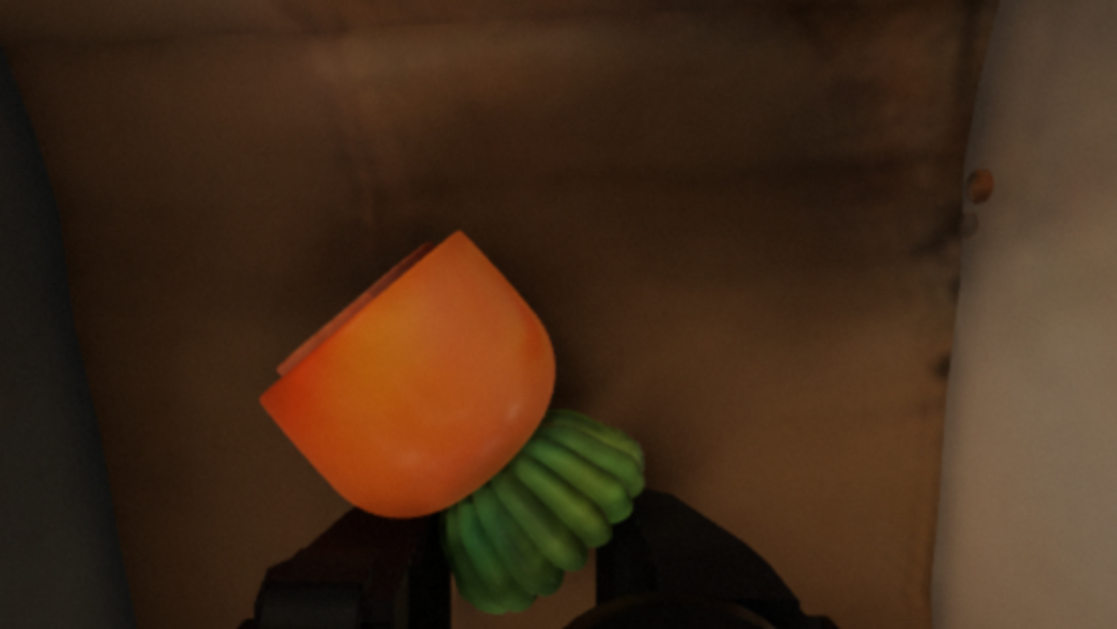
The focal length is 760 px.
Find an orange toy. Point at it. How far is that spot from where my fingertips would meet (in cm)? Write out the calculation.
Where the fingertips would meet: pixel (527, 561), depth ≈ 12.5 cm
Orange toy: pixel (436, 326), depth ≈ 9.1 cm
Forward = object depth - fingertip depth = 9.1 - 12.5 = -3.4 cm
Right of the fingertips ≈ -1.1 cm
Down from the fingertips ≈ -4.0 cm
Straight-line distance = √(forward² + right² + down²) = √((-3.4)² + (-1.1)² + (-4.0)²) = 5.4 cm
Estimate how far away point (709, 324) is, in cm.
12.8
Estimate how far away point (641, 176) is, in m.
0.12
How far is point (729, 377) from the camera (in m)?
0.13
